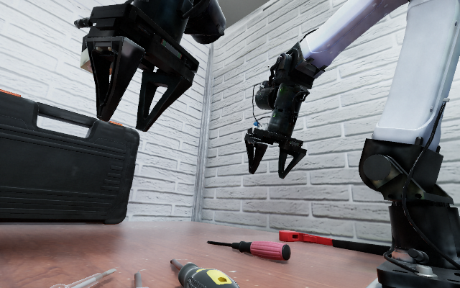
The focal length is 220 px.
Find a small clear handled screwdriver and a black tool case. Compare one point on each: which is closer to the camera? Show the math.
Small clear handled screwdriver: pixel (85, 284), depth ≈ 14.5 cm
Black tool case: pixel (34, 158), depth ≈ 49.3 cm
Compare the depths: 14.5 < 49.3
Answer: small clear handled screwdriver
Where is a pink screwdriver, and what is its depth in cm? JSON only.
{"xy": [282, 249], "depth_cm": 27.7}
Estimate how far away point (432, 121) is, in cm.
26.1
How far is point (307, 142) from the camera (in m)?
0.713
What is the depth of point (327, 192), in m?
0.638
